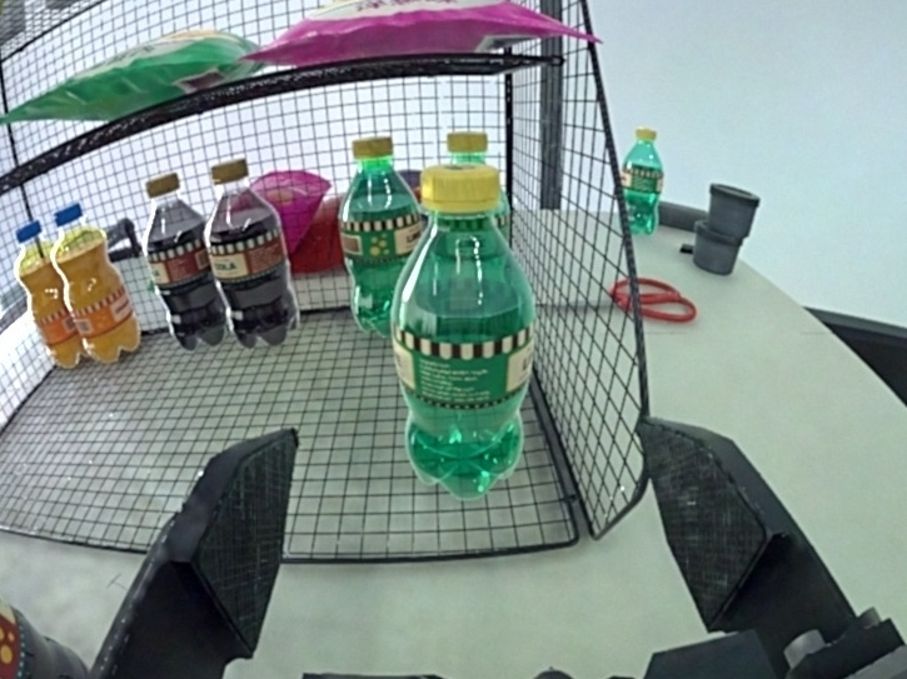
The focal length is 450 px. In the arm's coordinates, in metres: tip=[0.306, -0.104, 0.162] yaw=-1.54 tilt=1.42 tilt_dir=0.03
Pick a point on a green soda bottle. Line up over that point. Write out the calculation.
Green soda bottle: pixel (466, 397)
Going straight down, the gripper lands at: (462, 623)
Offset right in the image ≈ 0.004 m
Offset up in the image ≈ 0.060 m
Image right, in the arm's axes = (cos(yaw), sin(yaw)) = (cos(-1.54), sin(-1.54)) = (0.031, -1.000)
Image up, in the arm's axes = (-sin(yaw), cos(yaw)) = (1.000, 0.031)
Move = offset right × image right + offset up × image up = 0.004 × (0.031, -1.000) + 0.060 × (1.000, 0.031) = (0.060, -0.002) m
Target = tip + move = (0.306, -0.104) + (0.060, -0.002) = (0.366, -0.106) m
Distance to move = √(0.060² + (-0.002)²) = 0.060 m
Already lined up (within 0.02 m)? 0.060 ≥ 0.02, so no
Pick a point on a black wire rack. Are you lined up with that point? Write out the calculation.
Black wire rack: pixel (457, 58)
Going straight down, the gripper lands at: (462, 623)
Offset right in the image ≈ 0.008 m
Offset up in the image ≈ 0.124 m
Image right, in the arm's axes = (cos(yaw), sin(yaw)) = (cos(-1.54), sin(-1.54)) = (0.031, -1.000)
Image up, in the arm's axes = (-sin(yaw), cos(yaw)) = (1.000, 0.031)
Move = offset right × image right + offset up × image up = 0.008 × (0.031, -1.000) + 0.124 × (1.000, 0.031) = (0.124, -0.004) m
Target = tip + move = (0.306, -0.104) + (0.124, -0.004) = (0.430, -0.108) m
Distance to move = √(0.124² + (-0.004)²) = 0.124 m
Lined up (within 0.02 m)? 0.124 ≥ 0.02, so no
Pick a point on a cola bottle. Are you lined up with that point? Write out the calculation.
Cola bottle: pixel (255, 241)
Going straight down, the gripper lands at: (462, 623)
Offset right in the image ≈ -0.136 m
Offset up in the image ≈ 0.226 m
Image right, in the arm's axes = (cos(yaw), sin(yaw)) = (cos(-1.54), sin(-1.54)) = (0.031, -1.000)
Image up, in the arm's axes = (-sin(yaw), cos(yaw)) = (1.000, 0.031)
Move = offset right × image right + offset up × image up = -0.136 × (0.031, -1.000) + 0.226 × (1.000, 0.031) = (0.222, 0.143) m
Target = tip + move = (0.306, -0.104) + (0.222, 0.143) = (0.528, 0.039) m
Distance to move = √(0.222² + 0.143²) = 0.264 m
Lined up (within 0.02 m)? 0.264 ≥ 0.02, so no
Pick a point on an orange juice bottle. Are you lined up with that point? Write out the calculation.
Orange juice bottle: pixel (96, 318)
Going straight down, the gripper lands at: (462, 623)
Offset right in the image ≈ -0.319 m
Offset up in the image ≈ 0.229 m
Image right, in the arm's axes = (cos(yaw), sin(yaw)) = (cos(-1.54), sin(-1.54)) = (0.031, -1.000)
Image up, in the arm's axes = (-sin(yaw), cos(yaw)) = (1.000, 0.031)
Move = offset right × image right + offset up × image up = -0.319 × (0.031, -1.000) + 0.229 × (1.000, 0.031) = (0.219, 0.326) m
Target = tip + move = (0.306, -0.104) + (0.219, 0.326) = (0.525, 0.222) m
Distance to move = √(0.219² + 0.326²) = 0.393 m
Lined up (within 0.02 m)? 0.393 ≥ 0.02, so no
